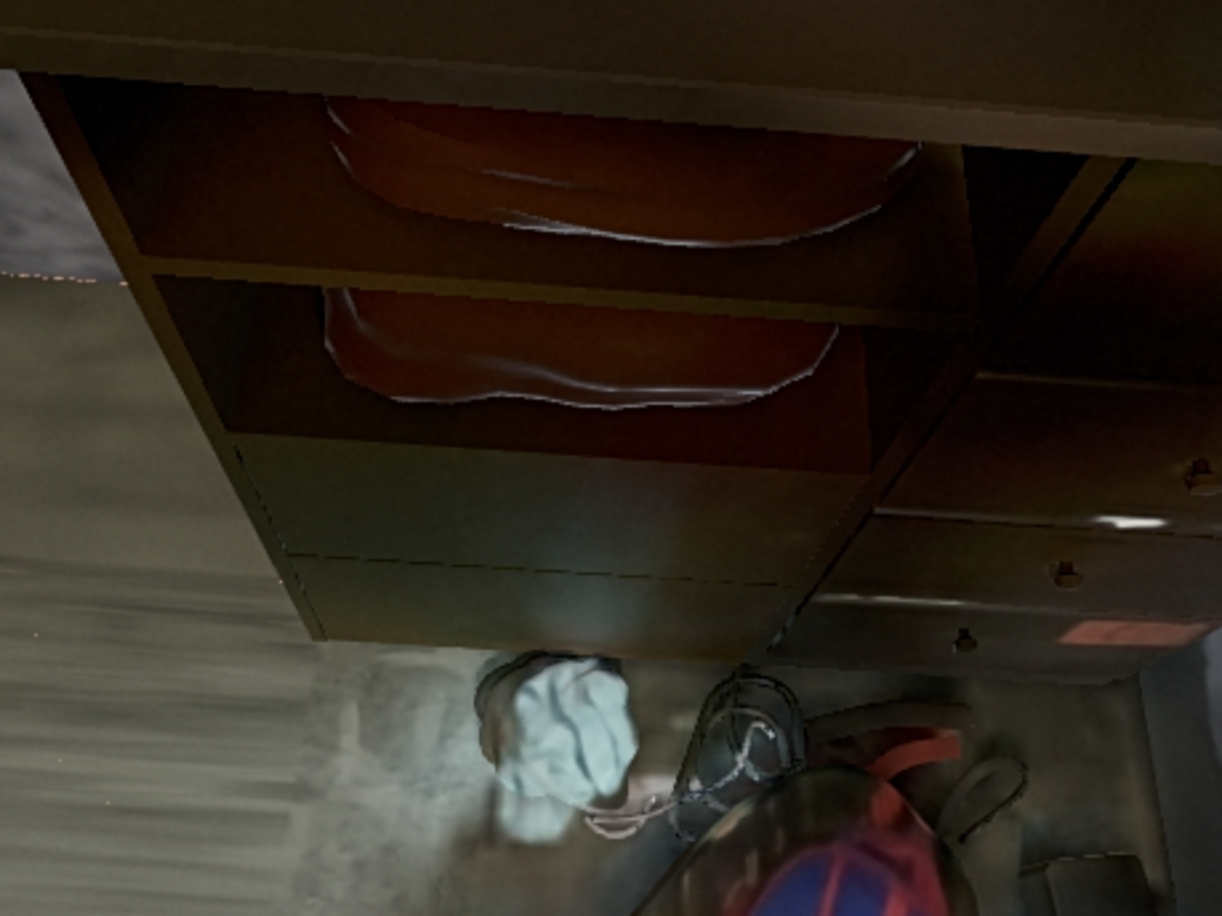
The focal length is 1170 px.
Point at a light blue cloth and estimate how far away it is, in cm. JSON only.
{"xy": [592, 733], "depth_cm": 130.7}
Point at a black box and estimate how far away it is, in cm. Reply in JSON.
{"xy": [1058, 896], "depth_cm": 123.4}
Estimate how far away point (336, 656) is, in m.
1.388
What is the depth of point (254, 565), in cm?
143.3
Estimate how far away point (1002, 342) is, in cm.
71.6
